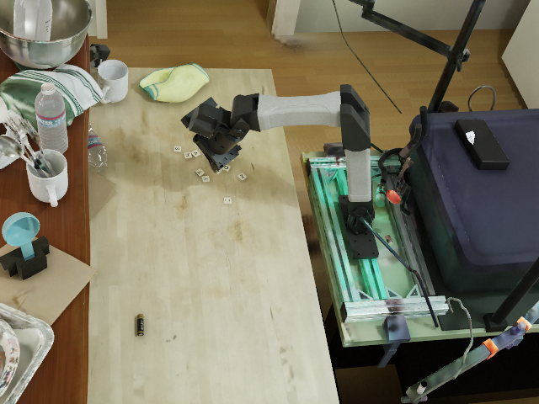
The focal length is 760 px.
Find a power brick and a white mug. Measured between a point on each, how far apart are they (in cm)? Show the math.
Power brick: at (493, 156), depth ~ 193.8 cm
White mug: at (117, 84), depth ~ 202.1 cm
Difference in the image plane ~ 100.0 cm
Depth difference = 202.1 - 193.8 = 8.3 cm
Distance = sqrt(difference in the image plane**2 + depth difference**2) = sqrt(100.0**2 + 8.3**2) = 100.3 cm
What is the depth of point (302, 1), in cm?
364.6
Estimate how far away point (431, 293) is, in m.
1.896
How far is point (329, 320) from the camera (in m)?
2.423
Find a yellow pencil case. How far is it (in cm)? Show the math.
Location: (178, 78)
Edges: (144, 91), (208, 76)
Apparent size = sqrt((208 - 144)**2 + (91 - 76)**2) = 66 px
True size ~ 19.4 cm
Distance = focal length * true size / apparent size = 760 * 19.4 / 66 = 223.4 cm
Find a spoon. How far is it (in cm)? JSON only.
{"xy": [12, 145], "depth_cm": 156.9}
